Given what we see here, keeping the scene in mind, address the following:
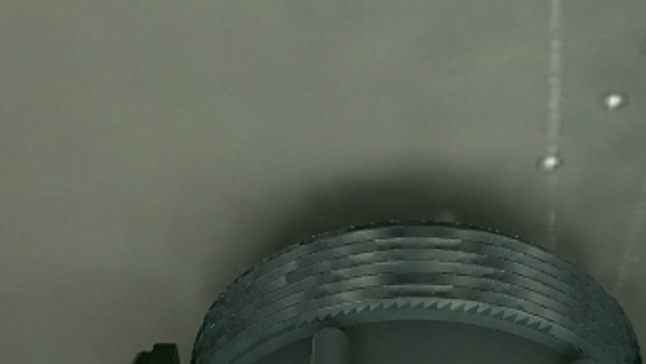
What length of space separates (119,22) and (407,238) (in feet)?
0.131

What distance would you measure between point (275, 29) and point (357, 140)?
0.74 inches

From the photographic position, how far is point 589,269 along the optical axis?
0.169m

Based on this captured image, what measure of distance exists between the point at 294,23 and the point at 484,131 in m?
0.027

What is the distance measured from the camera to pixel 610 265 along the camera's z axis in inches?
6.62

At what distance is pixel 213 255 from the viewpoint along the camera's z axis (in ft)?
0.561

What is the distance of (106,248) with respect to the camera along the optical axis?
0.171 m

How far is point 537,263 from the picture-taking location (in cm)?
14.4

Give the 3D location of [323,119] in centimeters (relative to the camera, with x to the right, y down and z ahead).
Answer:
(0.0, -0.7, 15.3)

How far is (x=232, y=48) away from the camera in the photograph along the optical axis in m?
0.147

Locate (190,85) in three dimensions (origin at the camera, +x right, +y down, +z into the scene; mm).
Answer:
(-15, -11, 151)

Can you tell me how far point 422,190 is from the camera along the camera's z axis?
0.527 feet

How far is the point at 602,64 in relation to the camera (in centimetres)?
14.5

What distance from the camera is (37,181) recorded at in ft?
0.535

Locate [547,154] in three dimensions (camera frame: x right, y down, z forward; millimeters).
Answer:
(27, -3, 155)

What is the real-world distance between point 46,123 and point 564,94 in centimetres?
6.2

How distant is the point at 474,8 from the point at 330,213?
0.037 m
